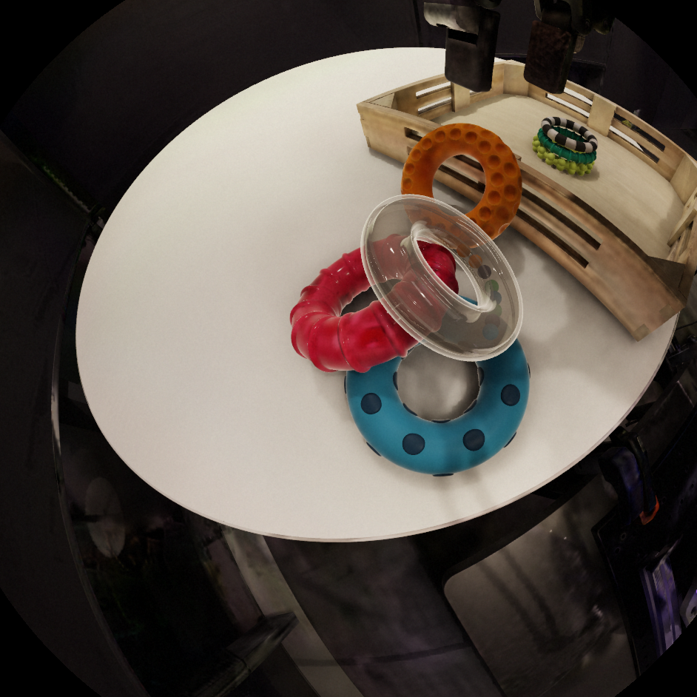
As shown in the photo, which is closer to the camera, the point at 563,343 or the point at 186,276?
the point at 563,343

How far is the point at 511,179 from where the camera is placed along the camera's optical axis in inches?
5.05

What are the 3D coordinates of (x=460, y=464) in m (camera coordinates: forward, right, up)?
(0.118, 0.050, -0.052)

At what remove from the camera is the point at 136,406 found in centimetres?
21.3

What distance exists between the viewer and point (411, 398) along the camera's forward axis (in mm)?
160

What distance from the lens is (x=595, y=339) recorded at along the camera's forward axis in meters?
0.141

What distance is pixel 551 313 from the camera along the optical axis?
0.507 ft

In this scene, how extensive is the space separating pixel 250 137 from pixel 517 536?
1.918 feet

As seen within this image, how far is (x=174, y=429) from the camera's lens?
0.633ft

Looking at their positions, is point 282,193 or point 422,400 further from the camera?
point 282,193

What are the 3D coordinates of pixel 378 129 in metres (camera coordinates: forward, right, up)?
(0.218, 0.026, 0.203)

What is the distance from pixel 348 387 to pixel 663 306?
0.628ft

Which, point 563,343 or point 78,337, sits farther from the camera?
point 78,337

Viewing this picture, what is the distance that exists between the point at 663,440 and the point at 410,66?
0.677 meters

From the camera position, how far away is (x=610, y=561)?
13.8cm

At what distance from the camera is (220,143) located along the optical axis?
37.0 centimetres

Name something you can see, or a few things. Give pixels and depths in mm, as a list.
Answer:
- red ring [334,335]: 123 mm
- light green ring [538,147]: 196 mm
- orange ring [485,150]: 132 mm
- striped ring [594,146]: 154 mm
- clear ring [501,304]: 110 mm
- blue ring [506,393]: 120 mm
